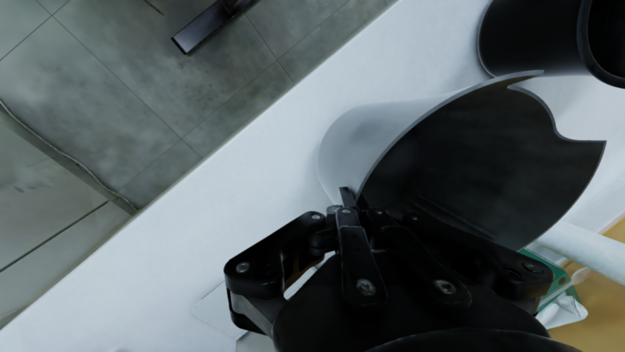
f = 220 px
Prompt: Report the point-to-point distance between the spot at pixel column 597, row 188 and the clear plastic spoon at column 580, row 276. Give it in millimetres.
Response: ~273 mm

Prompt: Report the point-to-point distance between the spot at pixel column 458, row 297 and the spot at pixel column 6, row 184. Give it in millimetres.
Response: ~1179 mm

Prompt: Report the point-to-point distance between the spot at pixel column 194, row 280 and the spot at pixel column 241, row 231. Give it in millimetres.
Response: ~107 mm

